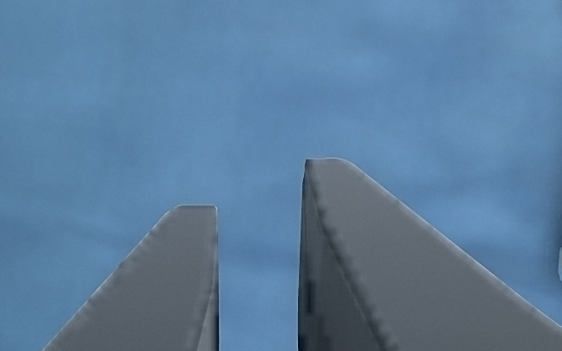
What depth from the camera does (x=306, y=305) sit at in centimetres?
7.4

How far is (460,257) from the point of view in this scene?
5.4cm

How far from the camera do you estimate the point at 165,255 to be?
0.213ft

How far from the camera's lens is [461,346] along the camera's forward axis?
0.043 metres

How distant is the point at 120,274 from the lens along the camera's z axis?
0.202 feet

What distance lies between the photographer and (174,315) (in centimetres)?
5.5

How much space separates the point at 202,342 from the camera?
0.180 ft

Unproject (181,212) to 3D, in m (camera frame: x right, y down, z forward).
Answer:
(-0.006, 0.002, 0.074)

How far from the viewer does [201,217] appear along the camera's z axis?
0.239 ft

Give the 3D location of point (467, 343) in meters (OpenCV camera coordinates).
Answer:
(0.007, 0.006, 0.043)

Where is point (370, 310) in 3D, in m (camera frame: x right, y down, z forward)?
(0.004, 0.005, 0.047)

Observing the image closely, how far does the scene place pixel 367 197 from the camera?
0.065 m
